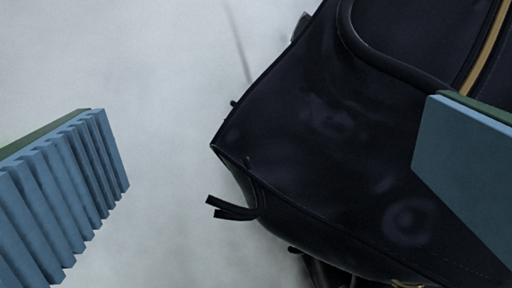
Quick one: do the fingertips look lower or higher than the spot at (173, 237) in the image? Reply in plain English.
The fingertips are higher in the image.
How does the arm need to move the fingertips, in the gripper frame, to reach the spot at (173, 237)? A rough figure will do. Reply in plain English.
9 cm to the left, 16 cm down and 14 cm forward, gripper frame.
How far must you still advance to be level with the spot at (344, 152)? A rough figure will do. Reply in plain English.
9 cm ahead.
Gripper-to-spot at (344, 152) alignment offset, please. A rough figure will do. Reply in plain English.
The move is 5 cm to the right and 5 cm down.
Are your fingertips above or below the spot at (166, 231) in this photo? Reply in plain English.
The fingertips appear above the spot at (166, 231) in the photo.
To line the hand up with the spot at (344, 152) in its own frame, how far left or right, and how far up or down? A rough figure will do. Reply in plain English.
The alignment correction needed for the spot at (344, 152) in the tool frame is 5 cm to the right and 5 cm down.
